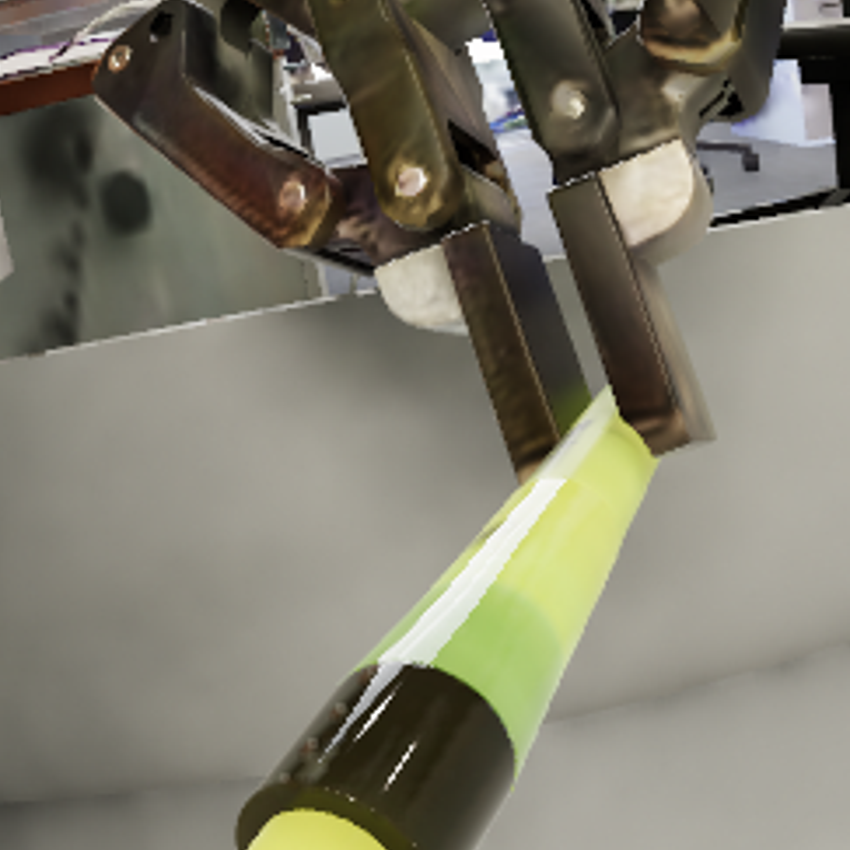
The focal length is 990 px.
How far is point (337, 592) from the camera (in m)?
0.205
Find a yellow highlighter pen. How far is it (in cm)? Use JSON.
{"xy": [599, 456], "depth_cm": 10.5}
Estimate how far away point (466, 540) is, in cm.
20.7
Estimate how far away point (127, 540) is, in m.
0.195
